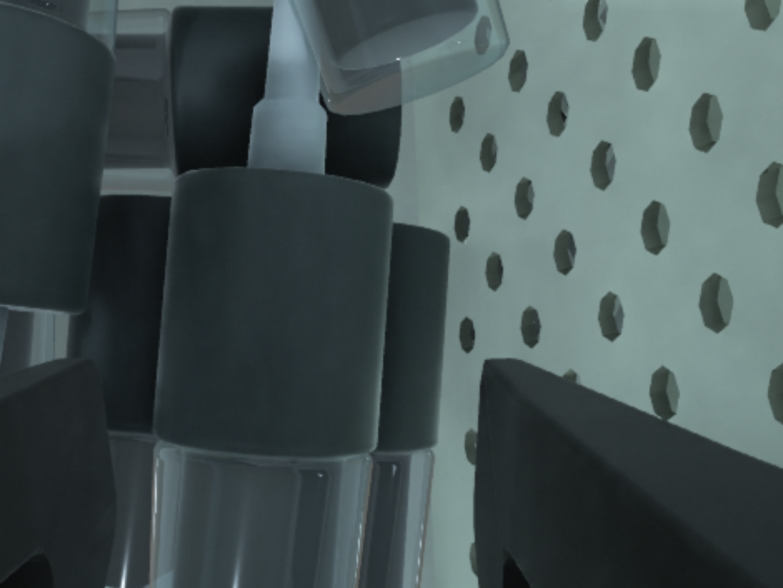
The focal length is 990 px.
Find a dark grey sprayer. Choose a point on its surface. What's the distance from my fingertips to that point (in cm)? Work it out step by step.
Where the fingertips would meet: pixel (293, 438), depth ~ 7.3 cm
Dark grey sprayer: pixel (312, 397), depth ~ 8.0 cm
Forward = object depth - fingertip depth = 8.0 - 7.3 = 0.7 cm
Right of the fingertips ~ 0.1 cm
Down from the fingertips ~ -0.2 cm
Total distance = sqrt(forward**2 + right**2 + down**2) = sqrt(0.7**2 + 0.1**2 + (-0.2)**2) = 0.7 cm
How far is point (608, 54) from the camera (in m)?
0.088
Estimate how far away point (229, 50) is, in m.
0.099
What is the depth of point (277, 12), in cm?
9.0
